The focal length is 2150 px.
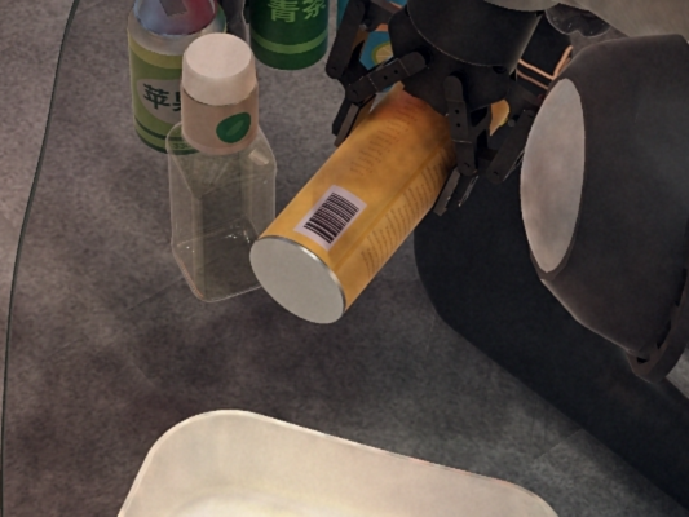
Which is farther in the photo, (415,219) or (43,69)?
(43,69)

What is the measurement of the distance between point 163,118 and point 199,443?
287 millimetres

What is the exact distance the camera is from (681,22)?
80.9 cm

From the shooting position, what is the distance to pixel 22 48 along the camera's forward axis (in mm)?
2140

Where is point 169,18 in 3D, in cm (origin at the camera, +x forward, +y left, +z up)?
(144.1, 11.7, 16.1)

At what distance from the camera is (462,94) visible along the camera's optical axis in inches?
50.06

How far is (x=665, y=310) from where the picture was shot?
70.4 centimetres

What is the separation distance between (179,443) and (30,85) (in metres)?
0.905

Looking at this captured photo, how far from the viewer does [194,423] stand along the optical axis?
1.267 m

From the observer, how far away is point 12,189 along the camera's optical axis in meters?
2.014

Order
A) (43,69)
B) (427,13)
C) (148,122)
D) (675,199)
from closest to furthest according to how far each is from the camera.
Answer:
(675,199) → (427,13) → (148,122) → (43,69)

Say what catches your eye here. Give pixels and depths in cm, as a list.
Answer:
- clear bottle (217, 221): 136.2 cm
- orange chips can (403, 162): 130.0 cm

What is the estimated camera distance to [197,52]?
1297mm

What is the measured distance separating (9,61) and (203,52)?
0.869 metres

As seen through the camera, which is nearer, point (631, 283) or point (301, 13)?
point (631, 283)

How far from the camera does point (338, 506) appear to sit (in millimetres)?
1296

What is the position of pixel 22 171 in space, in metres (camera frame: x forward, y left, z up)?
(2.030, 0.304, 0.082)

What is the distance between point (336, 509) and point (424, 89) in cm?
25.8
